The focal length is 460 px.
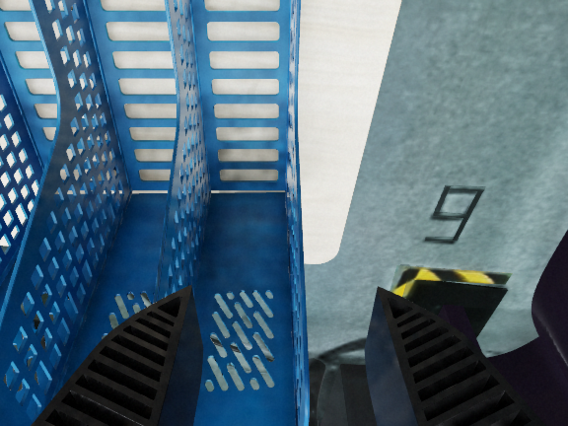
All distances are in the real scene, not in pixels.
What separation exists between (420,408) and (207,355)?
28.1cm

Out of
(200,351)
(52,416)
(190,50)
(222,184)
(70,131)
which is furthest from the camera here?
(222,184)

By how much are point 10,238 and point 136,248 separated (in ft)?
0.35

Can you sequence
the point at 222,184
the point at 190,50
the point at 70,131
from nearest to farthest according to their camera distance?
1. the point at 70,131
2. the point at 190,50
3. the point at 222,184

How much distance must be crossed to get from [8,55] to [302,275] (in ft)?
1.05

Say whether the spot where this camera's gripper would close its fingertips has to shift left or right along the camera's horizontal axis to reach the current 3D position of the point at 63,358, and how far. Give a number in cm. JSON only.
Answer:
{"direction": "left", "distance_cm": 15.5}

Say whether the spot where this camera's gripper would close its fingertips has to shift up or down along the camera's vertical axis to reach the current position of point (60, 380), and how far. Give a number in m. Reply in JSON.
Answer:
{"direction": "down", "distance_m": 0.090}

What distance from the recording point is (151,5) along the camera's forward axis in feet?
1.20

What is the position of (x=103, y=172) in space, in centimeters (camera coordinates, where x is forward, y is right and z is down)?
(39.6, -15.8, -3.6)

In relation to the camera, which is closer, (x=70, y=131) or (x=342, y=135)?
(x=70, y=131)

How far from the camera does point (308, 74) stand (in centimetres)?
40.7

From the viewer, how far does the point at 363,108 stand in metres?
0.43

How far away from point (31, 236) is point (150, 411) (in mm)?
238

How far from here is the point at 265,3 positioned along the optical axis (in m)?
0.37

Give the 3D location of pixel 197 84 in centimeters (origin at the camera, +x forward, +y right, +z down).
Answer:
(39.8, -7.5, -11.2)

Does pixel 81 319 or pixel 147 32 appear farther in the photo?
pixel 147 32

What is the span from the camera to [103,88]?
0.40 metres

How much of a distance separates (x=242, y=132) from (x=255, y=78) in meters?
0.06

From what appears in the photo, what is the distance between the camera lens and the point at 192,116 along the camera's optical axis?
1.218ft

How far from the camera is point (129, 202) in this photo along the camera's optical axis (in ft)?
1.54

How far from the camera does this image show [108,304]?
14.61 inches

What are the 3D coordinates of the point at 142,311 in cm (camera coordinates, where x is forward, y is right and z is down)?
(9.1, -2.8, 2.0)

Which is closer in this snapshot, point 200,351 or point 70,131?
point 200,351

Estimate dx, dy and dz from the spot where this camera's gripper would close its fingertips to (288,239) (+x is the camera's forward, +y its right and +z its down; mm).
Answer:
(314, 4, -1)

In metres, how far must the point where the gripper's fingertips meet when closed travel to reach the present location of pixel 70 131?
0.28

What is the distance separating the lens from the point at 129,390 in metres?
0.08

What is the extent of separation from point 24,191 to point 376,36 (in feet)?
1.27
